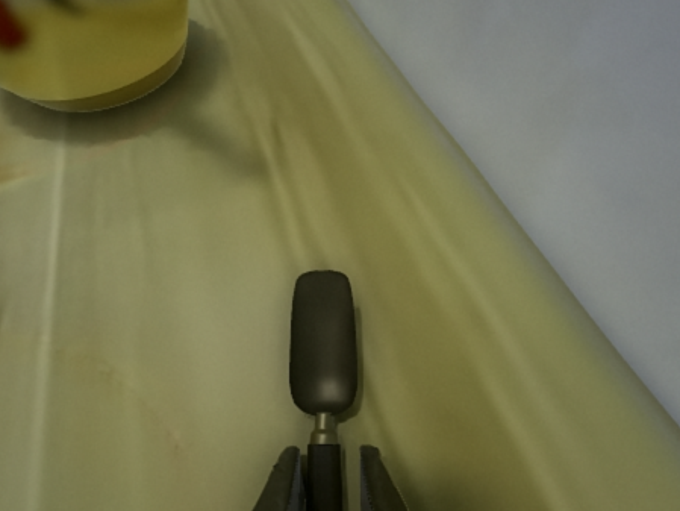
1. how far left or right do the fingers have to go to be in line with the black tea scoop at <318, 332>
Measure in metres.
left by 0.004 m
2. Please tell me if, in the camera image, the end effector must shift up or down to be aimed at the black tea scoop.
up
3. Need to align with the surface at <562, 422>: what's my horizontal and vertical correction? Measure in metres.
right by 0.073 m, up by 0.004 m
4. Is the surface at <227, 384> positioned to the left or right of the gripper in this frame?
left
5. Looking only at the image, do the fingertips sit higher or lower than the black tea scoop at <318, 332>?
lower
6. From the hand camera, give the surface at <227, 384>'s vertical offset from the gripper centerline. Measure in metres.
up by 0.010 m
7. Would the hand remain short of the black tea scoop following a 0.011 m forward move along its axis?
yes
